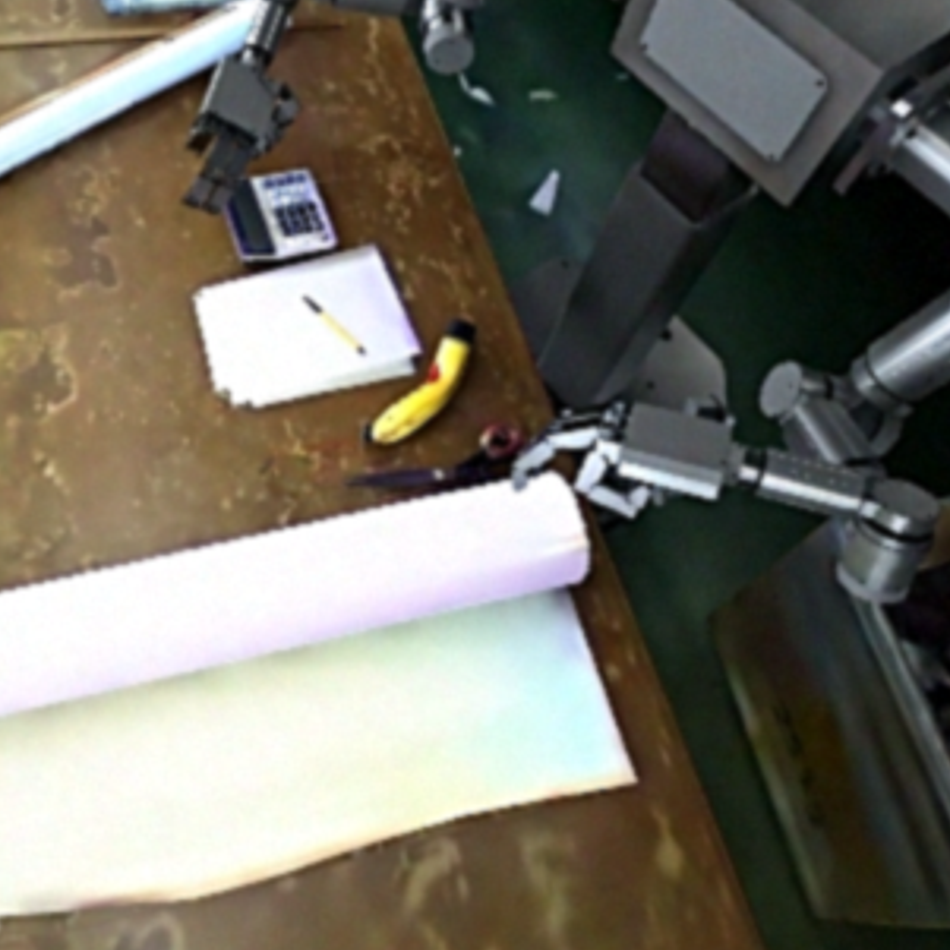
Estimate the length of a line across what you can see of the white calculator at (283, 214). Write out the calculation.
True size ≈ 16.1 cm
Edges: (230, 227), (324, 205)
Size in pixels = √((324 − 230)² + (227 − 205)²) = 97 px
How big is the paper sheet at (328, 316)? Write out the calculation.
True size ≈ 28.6 cm
Edges: (218, 347), (397, 297)
Size in pixels = √((397 − 218)² + (347 − 297)²) = 186 px
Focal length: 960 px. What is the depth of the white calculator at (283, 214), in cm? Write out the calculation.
Distance = focal length × true size / size in pixels = 960 × 16.1 / 97 = 159.3 cm
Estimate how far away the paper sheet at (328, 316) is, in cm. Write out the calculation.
Distance = focal length × true size / size in pixels = 960 × 28.6 / 186 = 147.6 cm
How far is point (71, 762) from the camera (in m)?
1.149
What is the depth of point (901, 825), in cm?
155.4
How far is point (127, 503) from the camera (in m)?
1.311
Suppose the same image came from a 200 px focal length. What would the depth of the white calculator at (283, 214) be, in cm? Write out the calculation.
Distance = focal length × true size / size in pixels = 200 × 16.1 / 97 = 33.2 cm
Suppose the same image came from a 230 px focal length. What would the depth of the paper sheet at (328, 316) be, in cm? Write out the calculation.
Distance = focal length × true size / size in pixels = 230 × 28.6 / 186 = 35.4 cm
